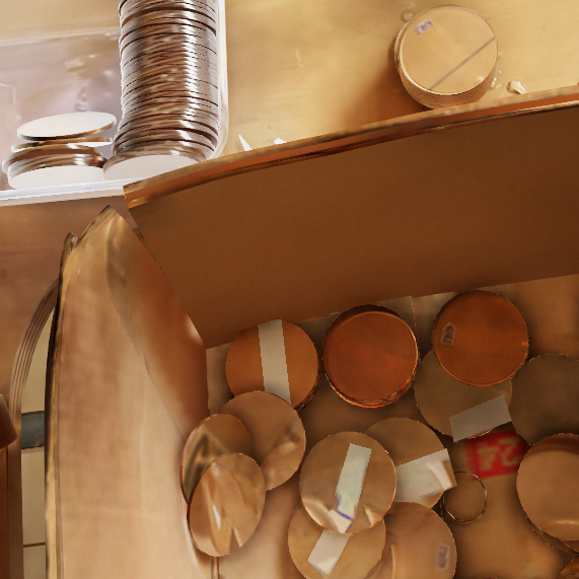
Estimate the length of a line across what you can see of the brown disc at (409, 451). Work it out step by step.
Physical size ≈ 4.7 cm
Edge pixels: (394, 416), (433, 506)
Apparent size = √((433 - 394)² + (506 - 416)²) = 98 px
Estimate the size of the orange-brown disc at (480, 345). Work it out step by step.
Physical size ≈ 5.0 cm
Edge pixels: (480, 290), (480, 386)
Apparent size = 386 - 290 = 96 px
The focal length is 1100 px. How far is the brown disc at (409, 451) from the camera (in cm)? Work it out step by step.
Distance from the camera = focal length × physical size / apparent size = 1100 × 4.7 / 98 = 52.8 cm
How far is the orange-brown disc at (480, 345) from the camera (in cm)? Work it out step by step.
Distance from the camera = focal length × physical size / apparent size = 1100 × 5.0 / 96 = 57.3 cm
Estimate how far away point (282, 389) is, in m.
0.573
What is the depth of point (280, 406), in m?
0.567
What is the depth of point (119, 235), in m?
0.465
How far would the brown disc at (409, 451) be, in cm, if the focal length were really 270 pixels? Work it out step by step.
Distance from the camera = focal length × physical size / apparent size = 270 × 4.7 / 98 = 12.9 cm
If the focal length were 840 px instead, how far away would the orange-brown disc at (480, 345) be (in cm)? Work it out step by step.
Distance from the camera = focal length × physical size / apparent size = 840 × 5.0 / 96 = 43.8 cm
